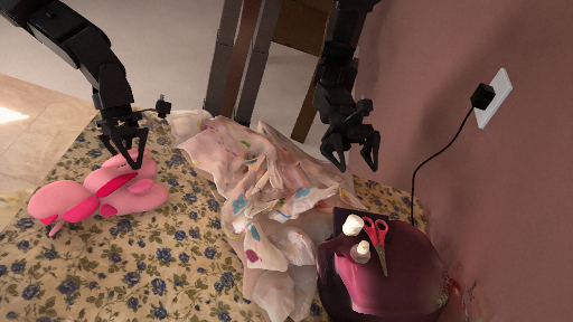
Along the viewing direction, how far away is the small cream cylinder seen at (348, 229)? 82.9 cm.
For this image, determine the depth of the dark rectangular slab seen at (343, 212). 88.5 cm.
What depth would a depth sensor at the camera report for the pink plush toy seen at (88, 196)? 83.1 cm.
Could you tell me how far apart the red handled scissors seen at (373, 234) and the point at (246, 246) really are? 23.3 cm.
